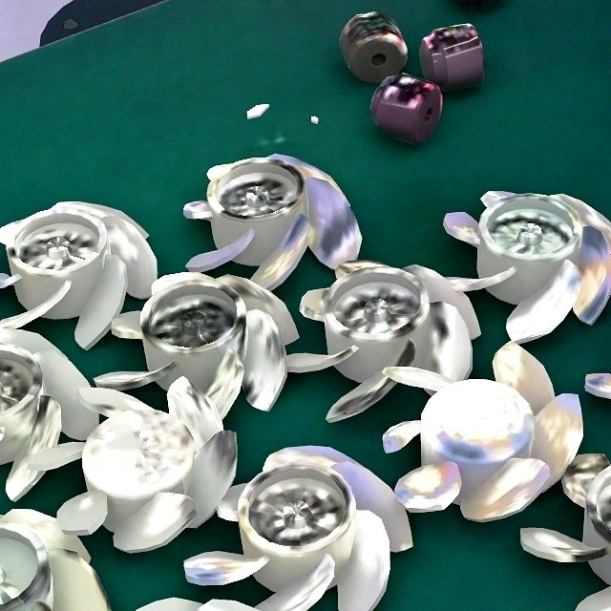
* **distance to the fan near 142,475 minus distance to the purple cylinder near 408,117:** -9.8 cm
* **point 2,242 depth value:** 51.6 cm
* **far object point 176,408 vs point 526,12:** point 526,12
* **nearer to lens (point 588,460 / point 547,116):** point 588,460
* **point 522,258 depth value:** 49.3 cm
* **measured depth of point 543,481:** 43.8 cm
